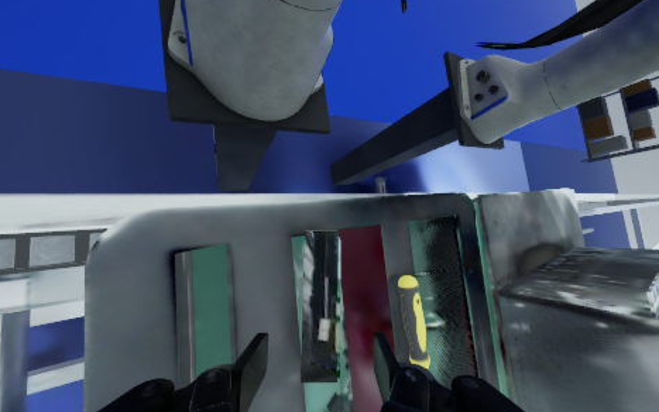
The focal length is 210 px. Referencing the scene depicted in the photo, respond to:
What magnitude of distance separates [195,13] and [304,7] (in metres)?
0.10

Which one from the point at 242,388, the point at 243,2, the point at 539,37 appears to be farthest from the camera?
the point at 539,37

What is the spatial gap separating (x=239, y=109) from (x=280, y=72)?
0.08 m

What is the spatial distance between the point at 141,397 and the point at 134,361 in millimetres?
81

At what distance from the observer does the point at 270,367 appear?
0.15 meters

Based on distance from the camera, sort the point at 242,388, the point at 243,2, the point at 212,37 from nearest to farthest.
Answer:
the point at 242,388 < the point at 243,2 < the point at 212,37

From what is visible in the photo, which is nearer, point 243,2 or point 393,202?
point 243,2

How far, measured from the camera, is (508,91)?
43.0 centimetres

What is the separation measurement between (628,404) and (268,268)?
0.40 m

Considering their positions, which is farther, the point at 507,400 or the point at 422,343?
the point at 422,343

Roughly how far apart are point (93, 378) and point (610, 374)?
455 mm

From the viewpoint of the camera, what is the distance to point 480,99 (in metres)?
0.48

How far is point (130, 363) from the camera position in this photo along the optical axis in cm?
12.5

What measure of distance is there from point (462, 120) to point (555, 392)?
50.6 cm

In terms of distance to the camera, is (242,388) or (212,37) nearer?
(242,388)

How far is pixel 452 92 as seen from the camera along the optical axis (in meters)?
0.50

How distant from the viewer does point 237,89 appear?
0.24 metres

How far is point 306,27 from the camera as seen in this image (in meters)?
0.17

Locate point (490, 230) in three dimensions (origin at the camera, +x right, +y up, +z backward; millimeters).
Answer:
(254, -38, -317)

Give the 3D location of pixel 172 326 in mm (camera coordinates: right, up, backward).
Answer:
(-97, -75, -134)

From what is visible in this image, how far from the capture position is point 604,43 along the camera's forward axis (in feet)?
1.05

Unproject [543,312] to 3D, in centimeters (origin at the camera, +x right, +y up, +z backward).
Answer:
(28.0, -13.8, -26.0)

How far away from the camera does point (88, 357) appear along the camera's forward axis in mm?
119
